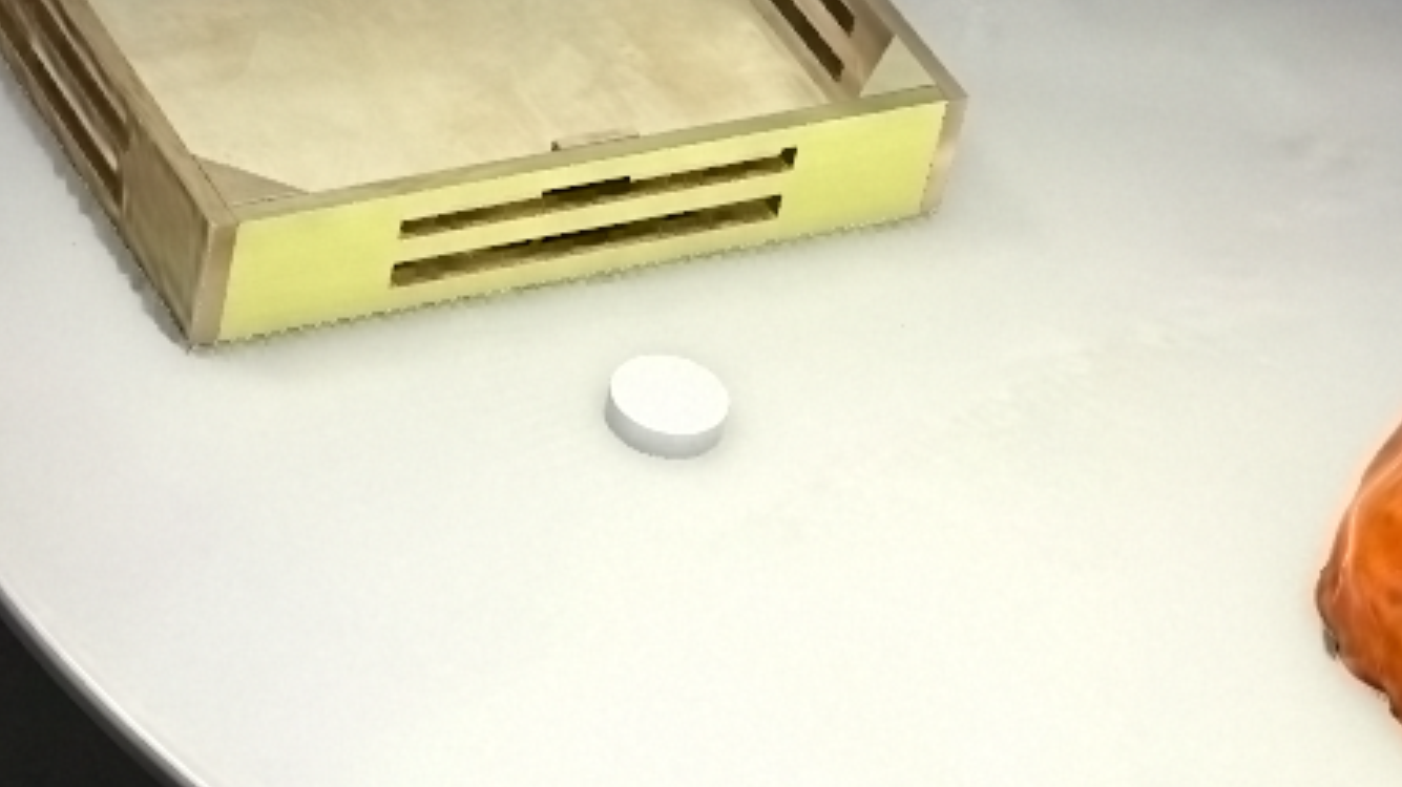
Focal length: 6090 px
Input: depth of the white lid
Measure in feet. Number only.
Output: 6.4
